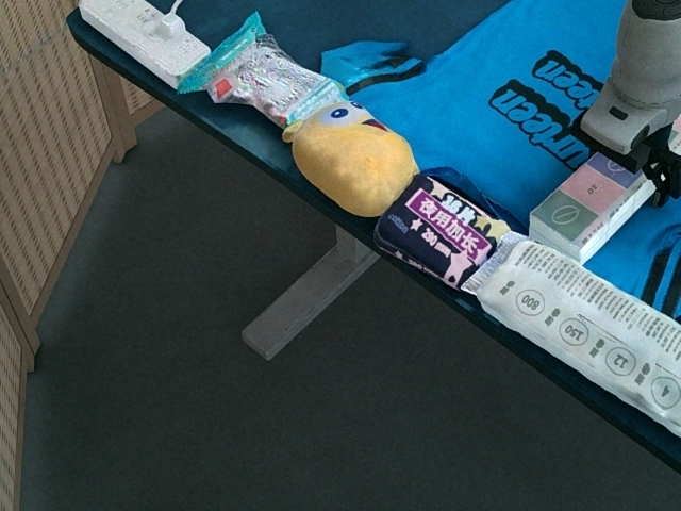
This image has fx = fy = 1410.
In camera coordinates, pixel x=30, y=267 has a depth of two hundred fifty centimetres.
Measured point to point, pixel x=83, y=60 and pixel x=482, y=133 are one hundred centimetres apart.
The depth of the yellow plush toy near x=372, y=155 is one hundred sixty-seven centimetres.
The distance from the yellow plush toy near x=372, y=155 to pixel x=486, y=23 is thirty-five centimetres.
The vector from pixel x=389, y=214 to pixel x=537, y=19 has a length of forty-two centimetres.
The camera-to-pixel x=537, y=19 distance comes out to one hundred ninety-two centimetres.
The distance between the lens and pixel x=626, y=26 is one hundred fifty-one centimetres.
